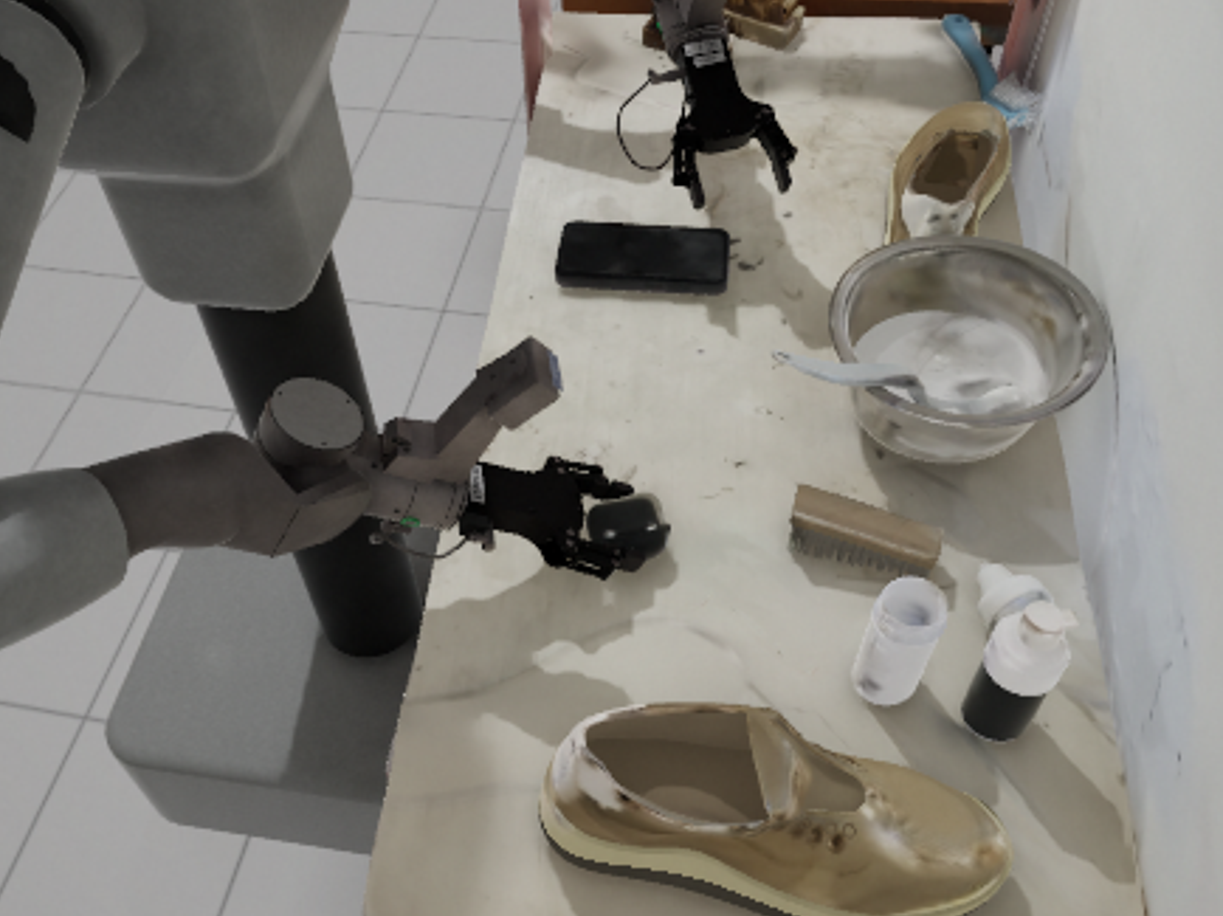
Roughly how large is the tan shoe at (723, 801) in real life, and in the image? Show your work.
True size ≈ 28.4 cm
Edge pixels: (555, 755), (1005, 878)
Apparent size = √((1005 − 555)² + (878 − 755)²) = 467 px
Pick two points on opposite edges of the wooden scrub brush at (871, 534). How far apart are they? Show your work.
True size ≈ 11.1 cm
Edge pixels: (792, 517), (941, 549)
Apparent size = √((941 − 792)² + (549 − 517)²) = 152 px
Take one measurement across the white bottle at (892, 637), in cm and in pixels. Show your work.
True size ≈ 4.5 cm
Edge pixels: (868, 625), (929, 656)
Apparent size = √((929 − 868)² + (656 − 625)²) = 68 px
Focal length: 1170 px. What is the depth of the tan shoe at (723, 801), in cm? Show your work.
Distance from the camera = focal length × true size ÷ apparent size = 1170 × 28.4 ÷ 467 = 71.2 cm
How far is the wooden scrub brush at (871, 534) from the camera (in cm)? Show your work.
Distance from the camera = focal length × true size ÷ apparent size = 1170 × 11.1 ÷ 152 = 85.4 cm
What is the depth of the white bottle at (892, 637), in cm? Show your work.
Distance from the camera = focal length × true size ÷ apparent size = 1170 × 4.5 ÷ 68 = 77.4 cm
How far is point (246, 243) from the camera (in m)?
0.894
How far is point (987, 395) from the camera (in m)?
0.958
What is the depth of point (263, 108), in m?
0.781
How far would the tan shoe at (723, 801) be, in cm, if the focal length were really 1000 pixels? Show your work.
Distance from the camera = focal length × true size ÷ apparent size = 1000 × 28.4 ÷ 467 = 60.8 cm
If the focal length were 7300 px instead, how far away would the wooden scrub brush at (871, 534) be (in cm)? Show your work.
Distance from the camera = focal length × true size ÷ apparent size = 7300 × 11.1 ÷ 152 = 533.1 cm
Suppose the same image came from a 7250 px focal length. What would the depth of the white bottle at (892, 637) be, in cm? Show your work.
Distance from the camera = focal length × true size ÷ apparent size = 7250 × 4.5 ÷ 68 = 479.8 cm
